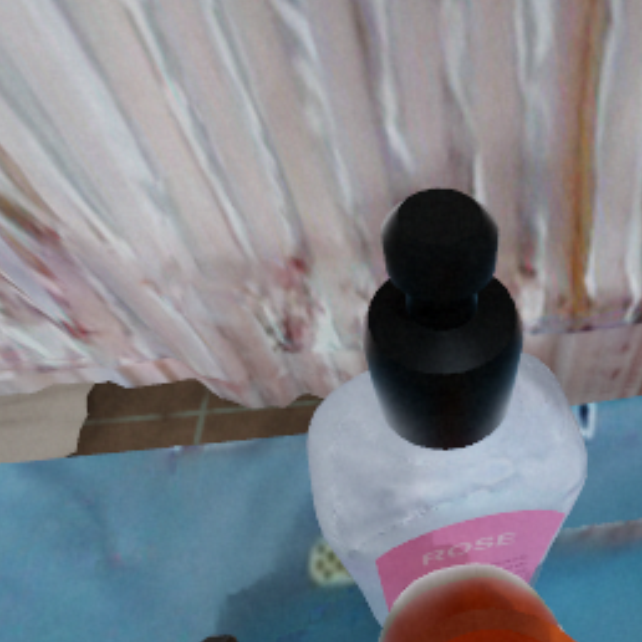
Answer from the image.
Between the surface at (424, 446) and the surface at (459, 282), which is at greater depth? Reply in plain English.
The surface at (424, 446) is farther.
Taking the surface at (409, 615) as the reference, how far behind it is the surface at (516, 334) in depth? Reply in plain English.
Depth difference is 3 cm.
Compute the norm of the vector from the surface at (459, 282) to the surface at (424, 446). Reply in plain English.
Straight line: 5 cm.
